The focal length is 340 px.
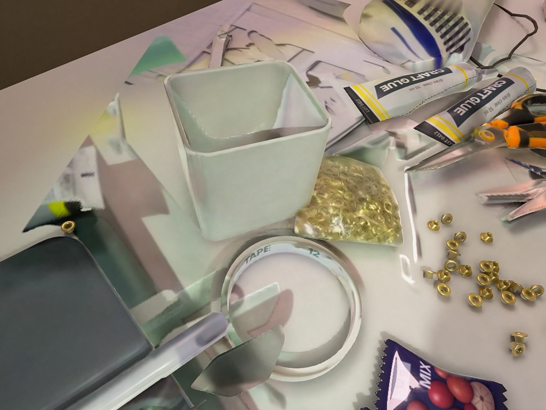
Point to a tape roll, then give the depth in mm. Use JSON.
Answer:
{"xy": [229, 282], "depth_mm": 195}

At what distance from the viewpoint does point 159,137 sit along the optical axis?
0.945 feet

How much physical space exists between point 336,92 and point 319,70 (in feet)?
0.134

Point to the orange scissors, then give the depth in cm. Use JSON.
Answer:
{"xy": [525, 125], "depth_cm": 29.2}

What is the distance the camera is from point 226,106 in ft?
0.789

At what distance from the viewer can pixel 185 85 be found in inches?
8.50

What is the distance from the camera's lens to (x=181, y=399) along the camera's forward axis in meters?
0.139

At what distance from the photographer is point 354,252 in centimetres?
22.9

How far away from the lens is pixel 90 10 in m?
1.331

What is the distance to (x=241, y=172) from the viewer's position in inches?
7.10

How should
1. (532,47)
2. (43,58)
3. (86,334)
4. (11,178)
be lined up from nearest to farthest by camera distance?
(86,334) → (11,178) → (532,47) → (43,58)

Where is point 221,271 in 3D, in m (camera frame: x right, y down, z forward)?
(-0.033, 0.042, 0.214)

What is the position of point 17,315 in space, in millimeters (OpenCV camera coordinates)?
(-118, 51, 155)

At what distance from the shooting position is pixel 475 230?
0.246 metres

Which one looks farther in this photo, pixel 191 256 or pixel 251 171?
pixel 191 256

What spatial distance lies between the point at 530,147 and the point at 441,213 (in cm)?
10.8

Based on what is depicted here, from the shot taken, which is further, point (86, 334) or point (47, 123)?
point (47, 123)

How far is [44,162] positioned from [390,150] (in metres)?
0.283

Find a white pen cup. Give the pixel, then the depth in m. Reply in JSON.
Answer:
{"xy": [260, 124], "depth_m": 0.266}

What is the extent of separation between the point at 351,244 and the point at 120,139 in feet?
0.678
